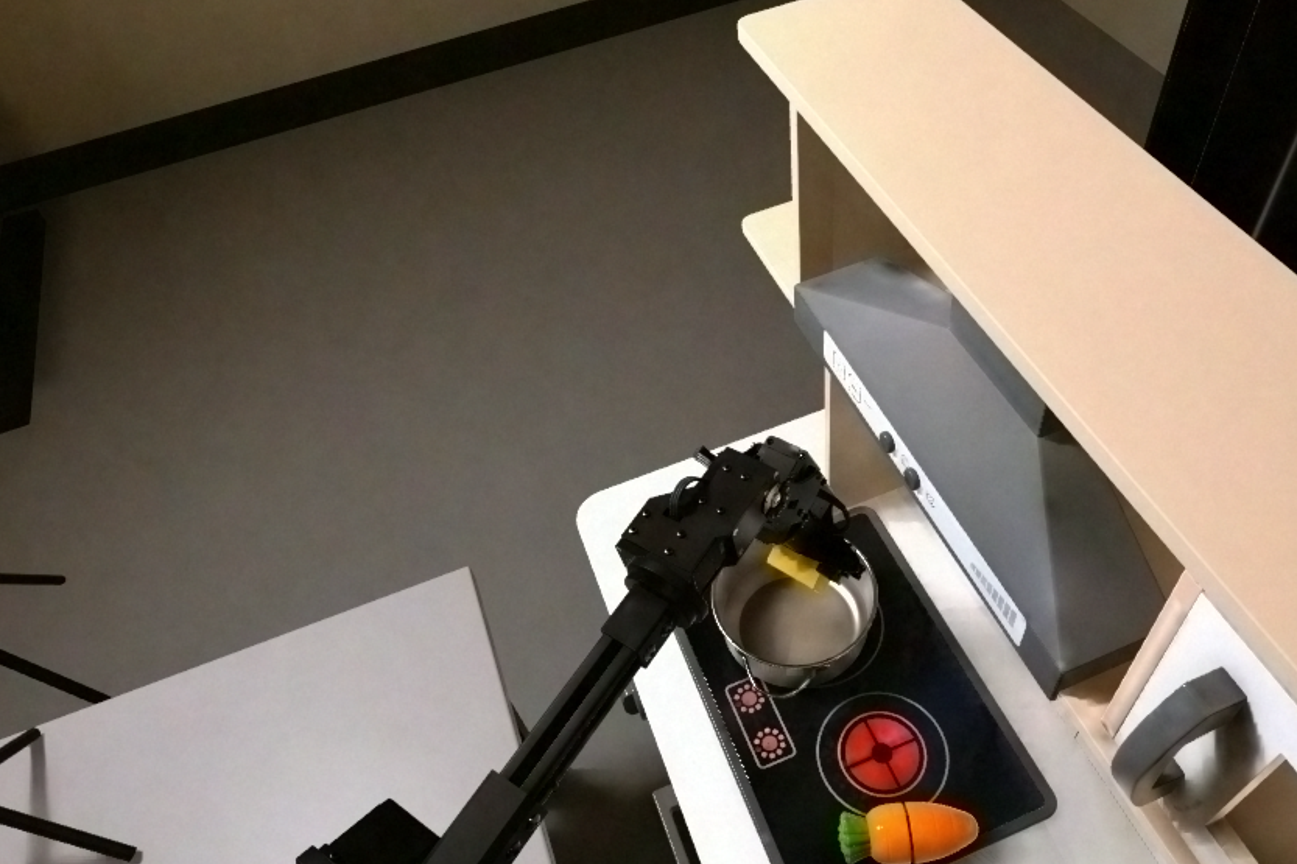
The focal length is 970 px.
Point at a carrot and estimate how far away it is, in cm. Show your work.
Position in the image: (945, 833)
Endpoints: (839, 833), (977, 833)
Apparent span = 977 − 839 = 138 px
Physical span ≈ 8.8 cm
Depth = focal length × physical span / apparent span = 970 × 8.8 / 138 = 61.9 cm
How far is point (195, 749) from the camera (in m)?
0.86
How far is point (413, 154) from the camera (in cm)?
217.9
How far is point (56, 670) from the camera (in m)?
1.43
